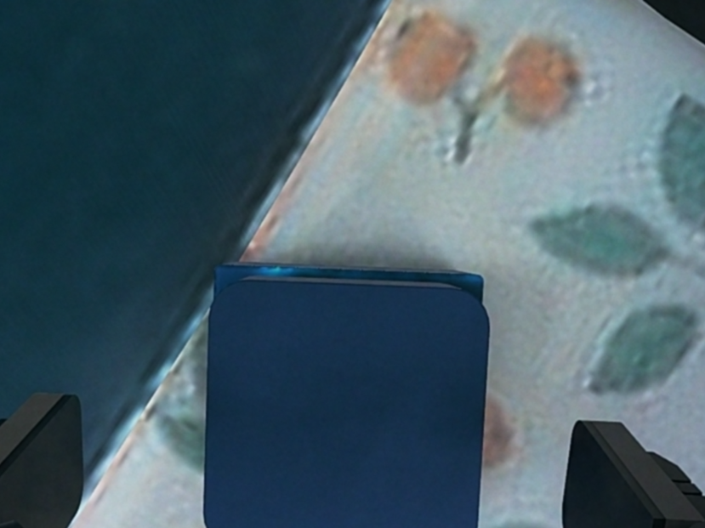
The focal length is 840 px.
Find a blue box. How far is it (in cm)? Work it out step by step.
Position in the image: (361, 415)
Opposite edges: (206, 406), (484, 417)
Size in the image = √((484 − 206)² + (417 − 406)²) = 278 px
True size ≈ 5.8 cm
Depth = focal length × true size ÷ size in the image = 840 × 5.8 ÷ 278 = 17.5 cm
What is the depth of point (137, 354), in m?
0.238
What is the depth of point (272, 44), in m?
0.228
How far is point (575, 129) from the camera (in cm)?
22.7
